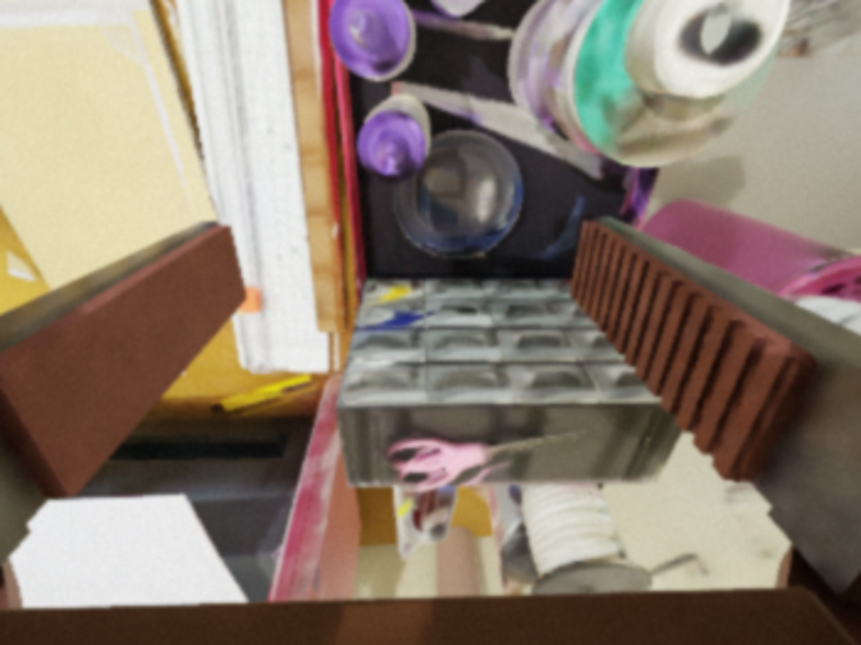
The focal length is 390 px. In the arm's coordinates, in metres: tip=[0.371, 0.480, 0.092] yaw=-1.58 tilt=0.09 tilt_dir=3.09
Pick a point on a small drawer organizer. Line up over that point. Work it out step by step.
Small drawer organizer: at (426, 338)
Going straight down, the gripper lands at: (411, 165)
Gap right in the picture ≈ 0.008 m
Gap up in the picture ≈ -0.124 m
Picture right, in the arm's axes = (cos(yaw), sin(yaw)) = (cos(-1.58), sin(-1.58)) = (-0.009, -1.000)
Picture up, in the arm's axes = (-sin(yaw), cos(yaw)) = (1.000, -0.009)
Move = gap right × picture right + gap up × picture up = 0.008 × (-0.009, -1.000) + (-0.124) × (1.000, -0.009) = (-0.124, -0.007) m
New position = tip + move = (0.371, 0.480) + (-0.124, -0.007) = (0.247, 0.473) m
Distance to move = √((-0.124)² + (-0.007)²) = 0.124 m
Lined up to begin with (within 0.02 m)? 0.124 ≥ 0.02, so no
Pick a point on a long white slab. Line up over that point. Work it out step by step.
Long white slab: at (266, 156)
Going straight down, the gripper lands at: (411, 165)
Gap right in the picture ≈ -0.111 m
Gap up in the picture ≈ -0.018 m, ignoring height (the point only appears above the landing spot because of the viewpoint)
Picture right, in the arm's axes = (cos(yaw), sin(yaw)) = (cos(-1.58), sin(-1.58)) = (-0.009, -1.000)
Picture up, in the arm's axes = (-sin(yaw), cos(yaw)) = (1.000, -0.009)
Move = gap right × picture right + gap up × picture up = -0.111 × (-0.009, -1.000) + (-0.018) × (1.000, -0.009) = (-0.017, 0.111) m
New position = tip + move = (0.371, 0.480) + (-0.017, 0.111) = (0.354, 0.591) m
Distance to move = √((-0.017)² + 0.111²) = 0.112 m
Lined up to begin with (within 0.02 m)? 0.112 ≥ 0.02, so no
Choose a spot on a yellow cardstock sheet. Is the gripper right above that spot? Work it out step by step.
Yellow cardstock sheet: at (75, 82)
Going straight down, the gripper lands at: (411, 165)
Gap right in the picture ≈ -0.229 m
Gap up in the picture ≈ 0.031 m
Picture right, in the arm's axes = (cos(yaw), sin(yaw)) = (cos(-1.58), sin(-1.58)) = (-0.009, -1.000)
Picture up, in the arm's axes = (-sin(yaw), cos(yaw)) = (1.000, -0.009)
Move = gap right × picture right + gap up × picture up = -0.229 × (-0.009, -1.000) + 0.031 × (1.000, -0.009) = (0.033, 0.229) m
New position = tip + move = (0.371, 0.480) + (0.033, 0.229) = (0.404, 0.709) m
Distance to move = √(0.033² + 0.229²) = 0.231 m
Lined up (within 0.02 m)? 0.231 ≥ 0.02, so no
